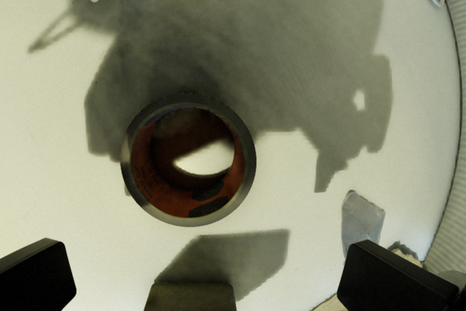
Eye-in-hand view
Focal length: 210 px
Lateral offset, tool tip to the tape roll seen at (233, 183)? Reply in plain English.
Maybe 0.010 m to the right.
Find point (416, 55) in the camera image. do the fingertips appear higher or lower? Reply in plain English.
In the camera image, the fingertips appear lower than point (416, 55).
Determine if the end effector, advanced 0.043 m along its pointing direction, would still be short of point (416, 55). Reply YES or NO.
NO
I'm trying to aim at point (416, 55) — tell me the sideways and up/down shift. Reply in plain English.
Go 0.149 m to the right and 0.103 m up.
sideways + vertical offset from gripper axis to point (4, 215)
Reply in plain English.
In the end effector's frame, pointing the fingers straight at point (4, 215) calls for a shift of 0.159 m to the left and 0.015 m down.
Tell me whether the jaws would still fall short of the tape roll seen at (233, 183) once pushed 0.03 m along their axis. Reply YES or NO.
NO
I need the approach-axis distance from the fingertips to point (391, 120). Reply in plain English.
0.029 m or so.
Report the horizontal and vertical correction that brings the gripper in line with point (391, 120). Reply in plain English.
0.112 m to the right and 0.054 m up, then it's aligned.
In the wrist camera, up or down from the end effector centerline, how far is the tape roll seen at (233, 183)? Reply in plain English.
0.026 m up in the wrist view.
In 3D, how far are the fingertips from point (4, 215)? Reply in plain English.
Roughly 0.164 m.
